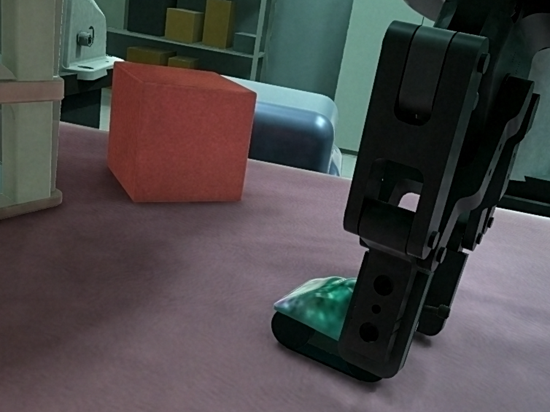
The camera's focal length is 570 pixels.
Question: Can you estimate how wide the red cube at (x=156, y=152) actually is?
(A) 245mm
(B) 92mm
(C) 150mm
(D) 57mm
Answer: (B)

